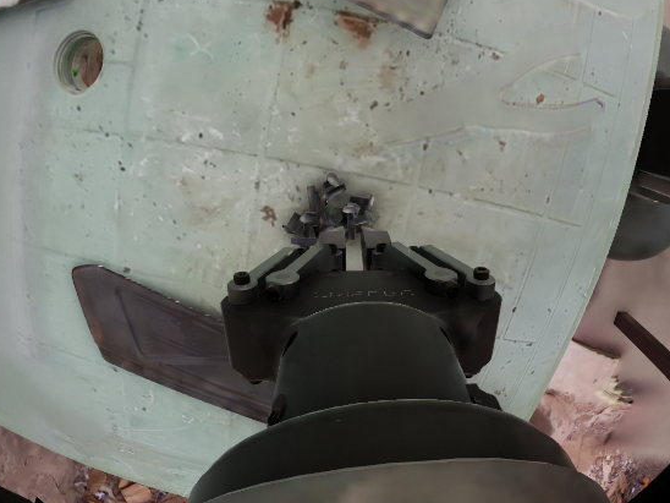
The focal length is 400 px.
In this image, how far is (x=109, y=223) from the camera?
0.821 ft

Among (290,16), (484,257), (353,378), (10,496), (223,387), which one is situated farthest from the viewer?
(223,387)

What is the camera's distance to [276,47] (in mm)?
212

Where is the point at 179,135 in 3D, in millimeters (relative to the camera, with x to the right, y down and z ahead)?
(-98, -72, 230)

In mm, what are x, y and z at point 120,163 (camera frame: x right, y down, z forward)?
(-143, -58, 236)

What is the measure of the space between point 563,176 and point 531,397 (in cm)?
18.8

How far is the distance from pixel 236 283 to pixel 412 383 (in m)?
0.072

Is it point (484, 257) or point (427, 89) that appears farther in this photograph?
point (484, 257)

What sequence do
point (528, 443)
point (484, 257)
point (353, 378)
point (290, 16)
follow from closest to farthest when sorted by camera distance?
point (528, 443) → point (353, 378) → point (290, 16) → point (484, 257)

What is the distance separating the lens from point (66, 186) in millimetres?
241

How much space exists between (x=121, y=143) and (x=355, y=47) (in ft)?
0.530

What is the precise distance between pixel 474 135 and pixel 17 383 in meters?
0.473

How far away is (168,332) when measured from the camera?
27.6cm

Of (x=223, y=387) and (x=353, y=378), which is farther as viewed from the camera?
(x=223, y=387)

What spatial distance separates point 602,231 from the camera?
0.249 metres

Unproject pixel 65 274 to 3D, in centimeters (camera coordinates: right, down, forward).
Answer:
(-21.1, 2.0, 26.4)

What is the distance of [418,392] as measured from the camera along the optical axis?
2.59 inches

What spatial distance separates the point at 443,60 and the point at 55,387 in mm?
424

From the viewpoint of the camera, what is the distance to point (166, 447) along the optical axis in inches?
12.74

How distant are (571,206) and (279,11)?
0.229 m

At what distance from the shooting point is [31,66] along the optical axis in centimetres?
20.9

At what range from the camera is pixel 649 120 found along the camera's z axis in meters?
0.522
